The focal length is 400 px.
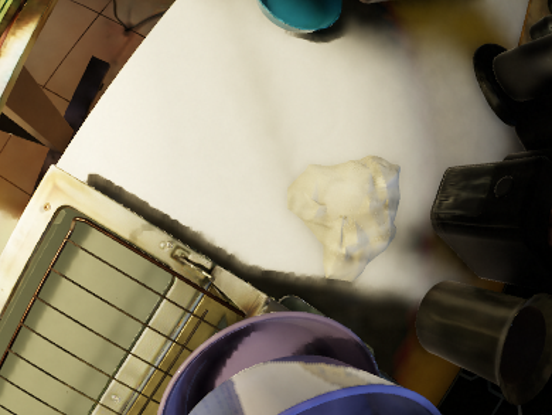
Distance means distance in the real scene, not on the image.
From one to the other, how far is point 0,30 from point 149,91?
1.161 feet

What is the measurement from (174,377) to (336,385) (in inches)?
3.27

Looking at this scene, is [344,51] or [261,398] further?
[344,51]

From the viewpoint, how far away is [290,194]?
0.483 metres

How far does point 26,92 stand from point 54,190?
46.4 centimetres

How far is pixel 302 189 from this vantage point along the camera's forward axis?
18.96 inches

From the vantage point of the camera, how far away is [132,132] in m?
0.438

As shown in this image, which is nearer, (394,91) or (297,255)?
(297,255)

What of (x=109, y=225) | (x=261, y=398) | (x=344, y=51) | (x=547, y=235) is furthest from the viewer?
(x=344, y=51)

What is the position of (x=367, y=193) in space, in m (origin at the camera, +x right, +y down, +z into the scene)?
(0.115, -0.020, 0.498)

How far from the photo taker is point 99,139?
427mm

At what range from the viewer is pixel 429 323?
0.509 meters

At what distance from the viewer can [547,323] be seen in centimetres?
41.4

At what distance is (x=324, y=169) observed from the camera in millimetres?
495

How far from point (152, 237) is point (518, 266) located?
0.444 metres

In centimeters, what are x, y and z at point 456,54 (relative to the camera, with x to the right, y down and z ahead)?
(30.4, -25.3, 59.3)

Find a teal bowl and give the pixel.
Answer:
[293, 4]

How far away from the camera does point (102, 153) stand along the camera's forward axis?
42.7 cm

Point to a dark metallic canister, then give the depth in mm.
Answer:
[486, 343], 405 mm
